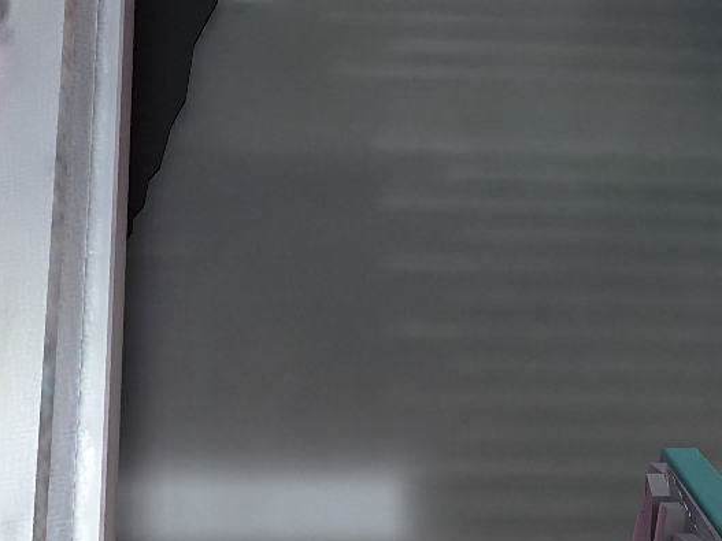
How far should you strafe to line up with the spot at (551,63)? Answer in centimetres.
Maybe 8.2cm right.
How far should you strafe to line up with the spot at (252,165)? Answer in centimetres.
Maybe 1.1cm left.
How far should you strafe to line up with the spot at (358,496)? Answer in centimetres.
Maybe 1.8cm right.
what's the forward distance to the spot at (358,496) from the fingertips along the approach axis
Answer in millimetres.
113mm in the pointing direction.
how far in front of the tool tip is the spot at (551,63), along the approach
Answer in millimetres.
Around 206mm forward.
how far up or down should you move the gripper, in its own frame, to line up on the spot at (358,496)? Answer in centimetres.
It's 7.3cm down in the gripper's frame.
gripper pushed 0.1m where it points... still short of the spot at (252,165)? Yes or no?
Yes.
